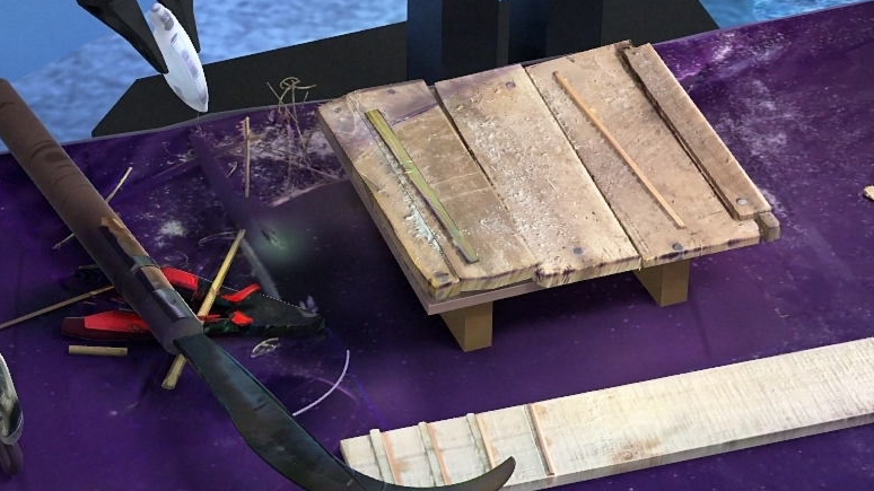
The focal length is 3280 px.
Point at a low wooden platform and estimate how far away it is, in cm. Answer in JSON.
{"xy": [501, 161], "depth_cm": 227.7}
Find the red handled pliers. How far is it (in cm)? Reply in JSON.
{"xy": [253, 307], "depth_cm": 225.6}
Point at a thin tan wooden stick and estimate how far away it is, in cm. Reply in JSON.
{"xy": [655, 192], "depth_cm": 225.3}
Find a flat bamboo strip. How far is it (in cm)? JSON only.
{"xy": [434, 204], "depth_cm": 223.3}
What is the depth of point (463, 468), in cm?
213.2
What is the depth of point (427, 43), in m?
2.732
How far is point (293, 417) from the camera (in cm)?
210.7
